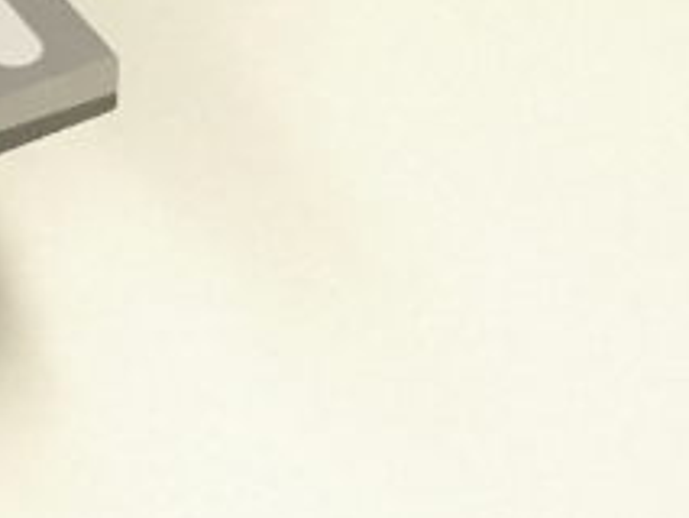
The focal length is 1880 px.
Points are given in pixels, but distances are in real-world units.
- dist point (21, 506) to point (302, 480): 4.9 centimetres
- point (512, 432) ↔ point (438, 364) distance: 2.0 centimetres
- point (438, 364) camera range: 35.2 centimetres
- camera depth of point (490, 338): 35.8 centimetres
- point (30, 276) to point (321, 467) dist: 6.6 centimetres
